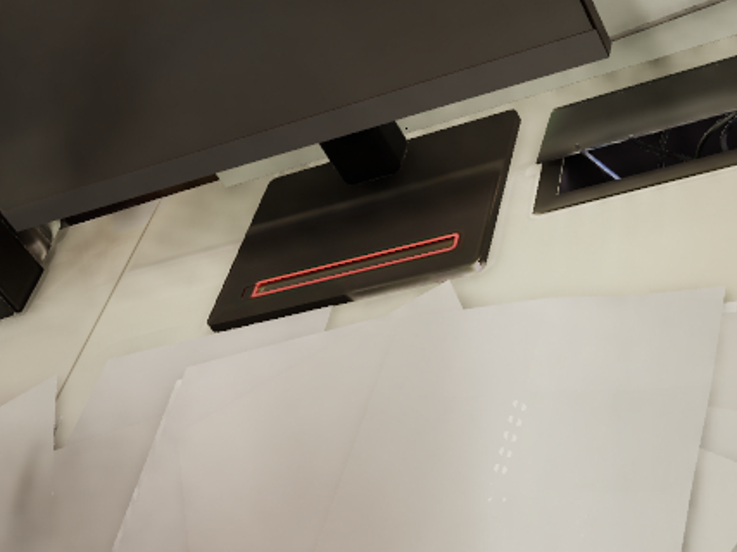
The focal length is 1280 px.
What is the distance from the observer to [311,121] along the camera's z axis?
839mm

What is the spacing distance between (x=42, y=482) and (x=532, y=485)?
0.408 m

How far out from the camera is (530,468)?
675 mm

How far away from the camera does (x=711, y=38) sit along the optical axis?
0.912 meters

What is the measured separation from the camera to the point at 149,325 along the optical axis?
3.330ft

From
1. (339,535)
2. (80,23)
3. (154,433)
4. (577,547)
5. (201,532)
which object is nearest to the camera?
(577,547)

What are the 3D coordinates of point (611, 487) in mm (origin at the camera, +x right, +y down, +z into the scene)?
(122, 106, 642)

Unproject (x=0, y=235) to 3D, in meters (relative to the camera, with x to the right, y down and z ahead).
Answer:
(-0.328, -0.036, 1.135)

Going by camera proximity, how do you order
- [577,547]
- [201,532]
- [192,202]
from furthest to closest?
[192,202], [201,532], [577,547]

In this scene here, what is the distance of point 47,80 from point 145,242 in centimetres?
27.3

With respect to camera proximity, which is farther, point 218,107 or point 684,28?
point 684,28

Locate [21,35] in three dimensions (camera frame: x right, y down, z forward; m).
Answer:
(-0.232, -0.161, 0.850)

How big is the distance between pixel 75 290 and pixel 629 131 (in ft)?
1.697

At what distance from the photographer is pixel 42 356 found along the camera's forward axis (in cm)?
106.4

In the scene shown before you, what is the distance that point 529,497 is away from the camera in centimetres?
66.0

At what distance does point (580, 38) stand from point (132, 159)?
0.337 meters

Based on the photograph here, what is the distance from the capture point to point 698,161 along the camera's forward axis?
82.0cm

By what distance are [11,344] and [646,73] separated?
58.1cm

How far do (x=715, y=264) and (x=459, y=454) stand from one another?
18.8 centimetres

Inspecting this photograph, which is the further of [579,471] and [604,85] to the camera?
[604,85]

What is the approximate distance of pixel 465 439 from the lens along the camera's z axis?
71.5 cm

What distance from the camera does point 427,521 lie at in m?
0.682
